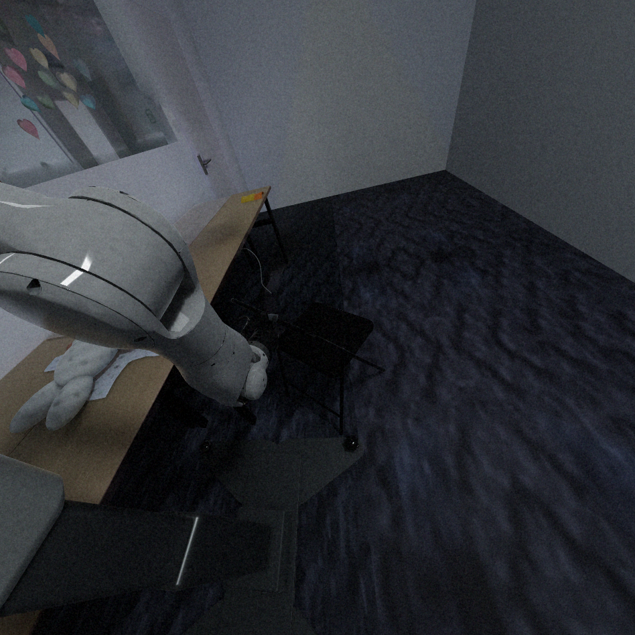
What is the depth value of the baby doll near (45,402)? Roughly 60.9cm.
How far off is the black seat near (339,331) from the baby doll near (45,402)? Roughly 102.4cm.
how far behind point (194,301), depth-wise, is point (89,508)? Roughly 4.5cm.
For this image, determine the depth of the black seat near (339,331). Roughly 104.5cm.
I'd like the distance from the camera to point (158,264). Roughly 18.3cm.
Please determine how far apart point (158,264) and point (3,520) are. Roughly 31.7cm.
